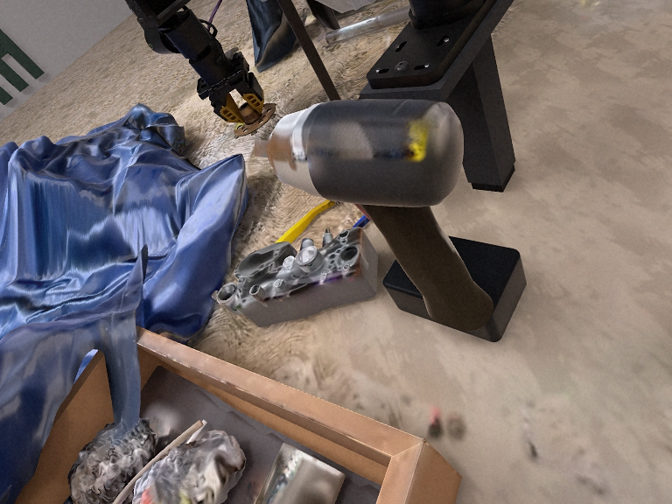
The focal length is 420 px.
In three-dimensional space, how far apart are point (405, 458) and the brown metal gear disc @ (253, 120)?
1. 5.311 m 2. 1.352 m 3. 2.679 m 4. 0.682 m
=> 4.
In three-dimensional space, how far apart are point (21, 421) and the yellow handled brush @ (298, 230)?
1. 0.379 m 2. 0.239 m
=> 1.
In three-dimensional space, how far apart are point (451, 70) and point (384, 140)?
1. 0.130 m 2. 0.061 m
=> 1.
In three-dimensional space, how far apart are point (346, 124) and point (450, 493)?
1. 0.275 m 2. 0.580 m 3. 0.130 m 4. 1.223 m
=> 1.
